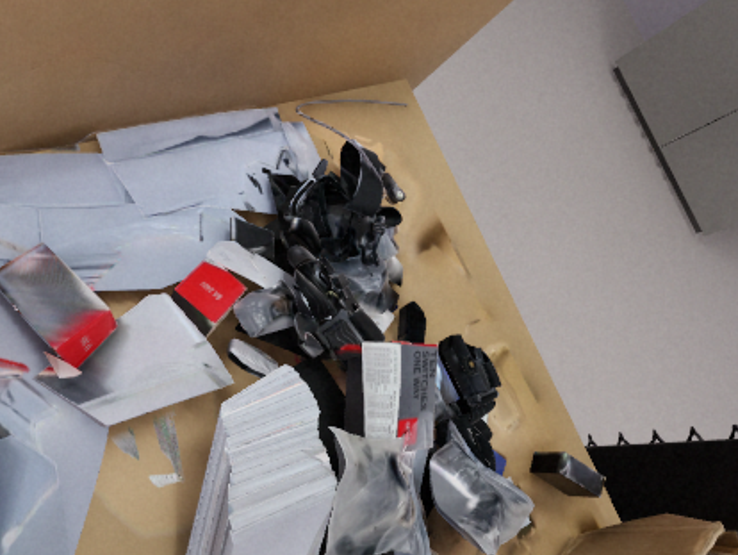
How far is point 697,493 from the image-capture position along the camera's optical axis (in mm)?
927

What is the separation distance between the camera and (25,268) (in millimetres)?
378

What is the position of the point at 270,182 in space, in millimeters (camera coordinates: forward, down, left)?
(630, -106, 133)

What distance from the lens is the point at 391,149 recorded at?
0.835m

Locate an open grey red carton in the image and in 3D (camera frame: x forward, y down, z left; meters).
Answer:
[393,400], at (0.484, 0.111, -0.006)

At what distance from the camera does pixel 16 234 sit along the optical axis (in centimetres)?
41.0

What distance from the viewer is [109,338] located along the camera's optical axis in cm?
41.2

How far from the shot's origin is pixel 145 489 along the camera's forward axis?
45.0 centimetres

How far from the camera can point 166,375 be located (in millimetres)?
425

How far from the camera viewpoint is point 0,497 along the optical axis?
0.323m

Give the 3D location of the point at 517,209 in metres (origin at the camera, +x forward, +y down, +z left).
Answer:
(2.355, -0.223, -0.454)

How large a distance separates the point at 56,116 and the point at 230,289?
0.238m
